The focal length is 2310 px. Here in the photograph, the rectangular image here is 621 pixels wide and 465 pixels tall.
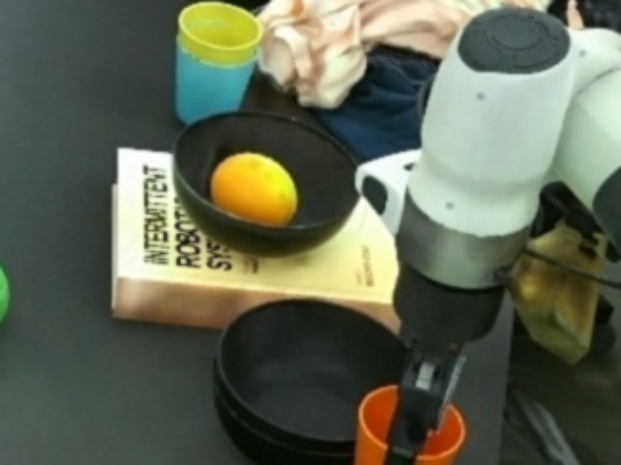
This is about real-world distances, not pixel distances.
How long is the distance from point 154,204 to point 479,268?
544mm

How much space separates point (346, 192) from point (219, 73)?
7.83 inches

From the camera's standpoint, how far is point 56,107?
7.139ft

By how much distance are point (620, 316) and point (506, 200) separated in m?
1.83

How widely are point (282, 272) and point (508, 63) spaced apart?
0.56m

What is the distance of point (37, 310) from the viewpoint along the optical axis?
1.94 m

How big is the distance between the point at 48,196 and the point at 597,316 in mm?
1257

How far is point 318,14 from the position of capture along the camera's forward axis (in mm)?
2248

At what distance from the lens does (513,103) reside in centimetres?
145.6

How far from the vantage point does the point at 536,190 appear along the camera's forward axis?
5.023ft

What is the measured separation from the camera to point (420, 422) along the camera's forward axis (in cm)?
158.2

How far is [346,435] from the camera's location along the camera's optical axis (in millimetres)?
1853

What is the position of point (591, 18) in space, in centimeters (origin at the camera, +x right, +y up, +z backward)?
(30.6, 23.4, -254.0)

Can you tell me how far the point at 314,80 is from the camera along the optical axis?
7.303ft

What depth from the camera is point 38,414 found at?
1.84 m

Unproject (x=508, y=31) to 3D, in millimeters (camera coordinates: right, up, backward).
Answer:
(125, 127, -1475)

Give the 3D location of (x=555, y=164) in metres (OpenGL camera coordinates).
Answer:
(0.162, 0.045, -1.537)

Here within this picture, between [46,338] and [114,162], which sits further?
[114,162]

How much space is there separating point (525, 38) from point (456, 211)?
0.12 meters
